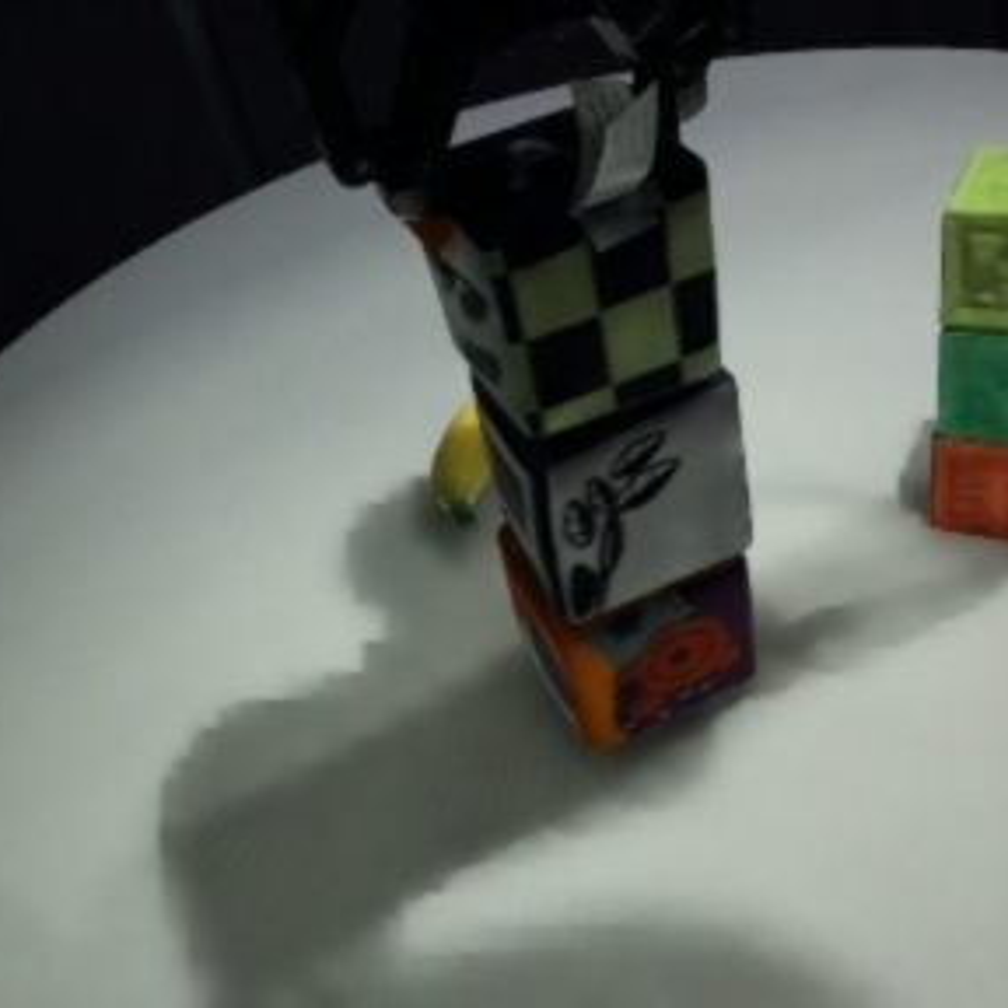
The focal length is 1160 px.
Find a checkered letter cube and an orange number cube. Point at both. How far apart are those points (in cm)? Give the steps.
Checkered letter cube: pixel (621, 232), depth: about 33.5 cm
Orange number cube: pixel (670, 673), depth: about 45.9 cm
Offset in the image plane: about 15.1 cm
Depth offset = 45.9 - 33.5 = 12.4 cm
Straight-line distance = sqrt(offset in the image plane^2 + depth offset^2) = sqrt(15.1^2 + 12.4^2) = 19.5 cm
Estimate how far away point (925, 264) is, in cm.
70.2
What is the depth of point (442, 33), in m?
0.320
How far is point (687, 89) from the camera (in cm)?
35.9
